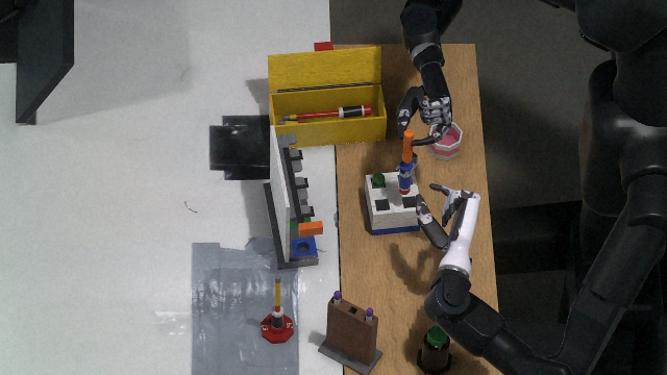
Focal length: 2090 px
Question: How far does the spot at pixel x=549, y=80 lie from the point of view of this shot? (in m) Digits only.
Answer: 5.00

Question: please estimate depth for the spot at pixel x=320, y=138
(in m) Digits only.
Answer: 3.93

Question: Work out how far the bin at x=322, y=91 is from the camera's viewpoint. (in m) Digits only.
Answer: 3.94

Question: For this image, is the dark brown holder at x=354, y=347 less than 2 meters away from the camera? (yes/no)
Answer: no

